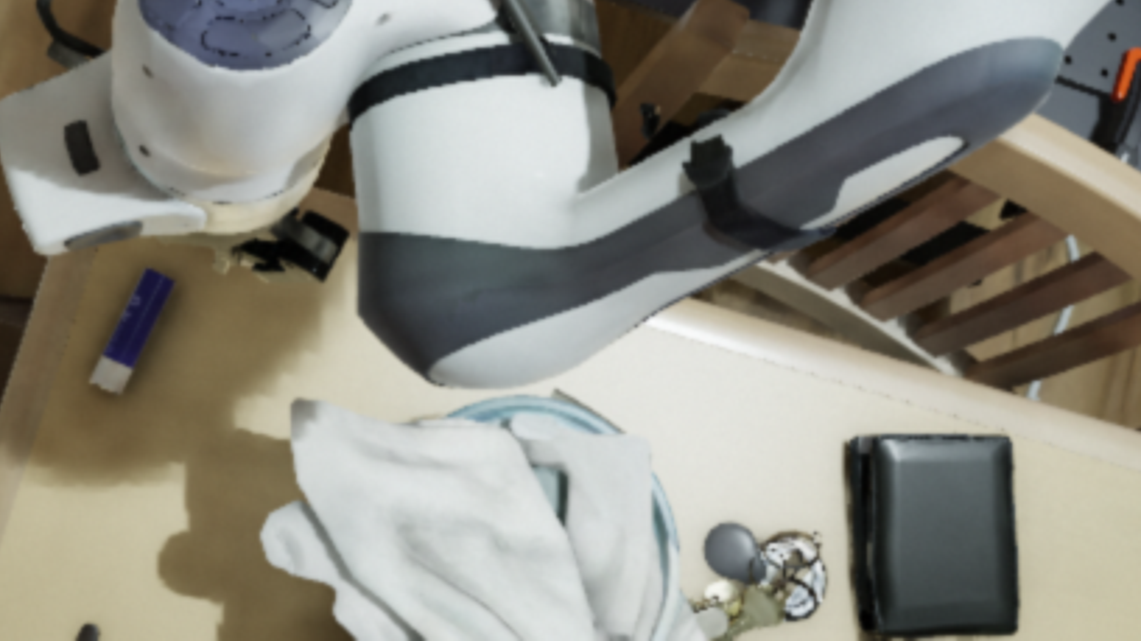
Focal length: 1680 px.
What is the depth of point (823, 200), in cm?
51.0
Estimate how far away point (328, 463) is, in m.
0.80
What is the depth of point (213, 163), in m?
0.59
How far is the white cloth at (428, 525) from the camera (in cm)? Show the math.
True size ≈ 19.7 cm
Endpoints: (271, 514), (656, 542)
Size in the image = √((656 − 271)² + (542 − 514)²) = 386 px
Distance = focal length × true size ÷ size in the image = 1680 × 19.7 ÷ 386 = 85.7 cm
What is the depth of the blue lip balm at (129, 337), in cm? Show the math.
True size ≈ 6.7 cm
Endpoints: (104, 388), (161, 274)
Size in the image = √((161 − 104)² + (388 − 274)²) = 127 px
Distance = focal length × true size ÷ size in the image = 1680 × 6.7 ÷ 127 = 88.6 cm
